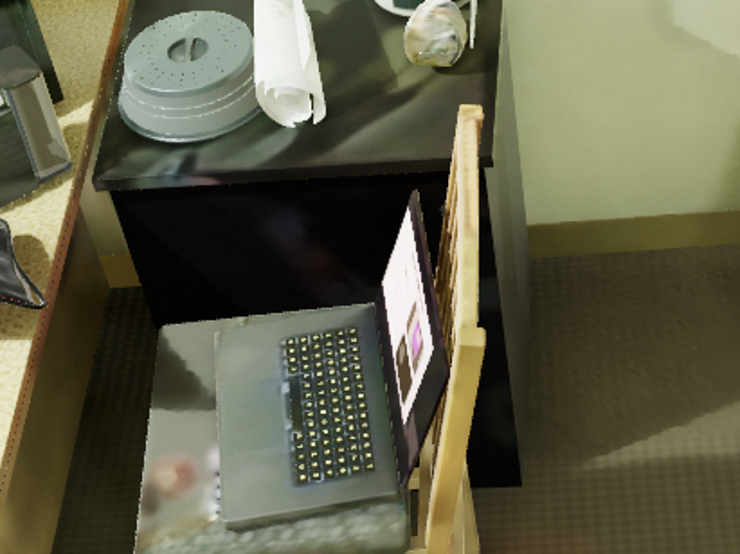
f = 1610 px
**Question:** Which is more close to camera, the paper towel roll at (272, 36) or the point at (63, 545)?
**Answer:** The paper towel roll at (272, 36)

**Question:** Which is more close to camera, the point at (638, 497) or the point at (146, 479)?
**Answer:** The point at (146, 479)

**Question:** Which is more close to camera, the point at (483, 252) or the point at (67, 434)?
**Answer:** The point at (483, 252)

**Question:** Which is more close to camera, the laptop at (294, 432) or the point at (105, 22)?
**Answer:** The laptop at (294, 432)

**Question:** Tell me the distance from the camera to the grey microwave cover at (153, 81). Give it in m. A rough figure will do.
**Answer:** 2.5 m

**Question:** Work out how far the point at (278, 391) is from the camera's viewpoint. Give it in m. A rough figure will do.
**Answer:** 2.4 m

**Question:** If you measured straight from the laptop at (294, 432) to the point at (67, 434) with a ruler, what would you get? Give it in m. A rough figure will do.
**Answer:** 1.0 m

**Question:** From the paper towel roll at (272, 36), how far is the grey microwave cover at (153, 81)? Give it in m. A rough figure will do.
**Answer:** 0.2 m

